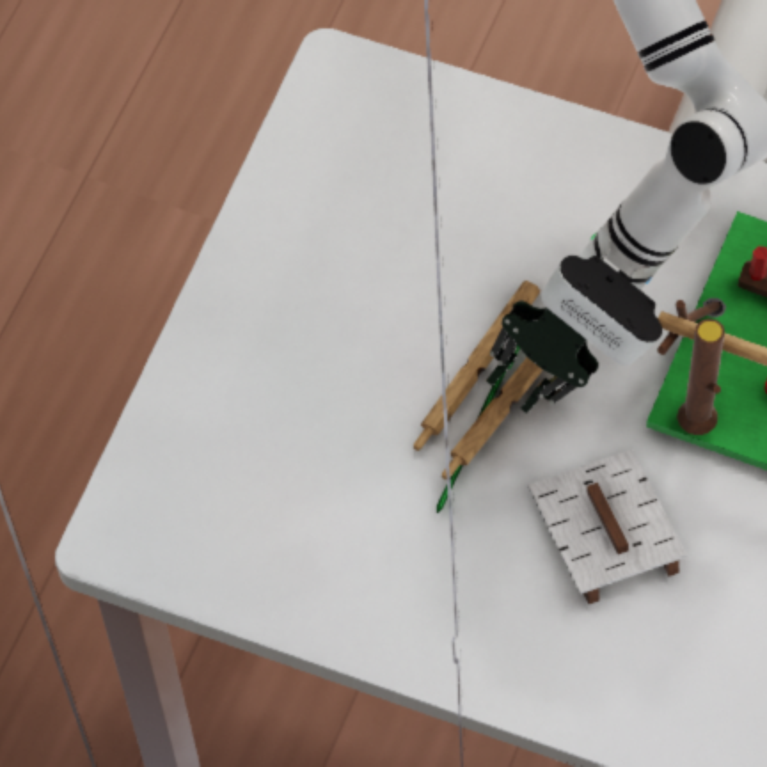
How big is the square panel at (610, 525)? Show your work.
True size ≈ 9.6 cm
Opposite edges: (559, 550), (658, 502)
Size in pixels = sqrt((658 - 559)^2 + (550 - 502)^2) = 110 px
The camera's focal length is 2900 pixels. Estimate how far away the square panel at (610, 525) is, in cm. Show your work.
Depth = focal length * true size / size in pixels = 2900 * 9.6 / 110 = 253.1 cm
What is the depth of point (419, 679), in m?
2.397
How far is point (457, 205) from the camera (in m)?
2.613
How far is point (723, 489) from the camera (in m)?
2.476
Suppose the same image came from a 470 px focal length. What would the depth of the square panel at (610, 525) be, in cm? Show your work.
Depth = focal length * true size / size in pixels = 470 * 9.6 / 110 = 41.0 cm
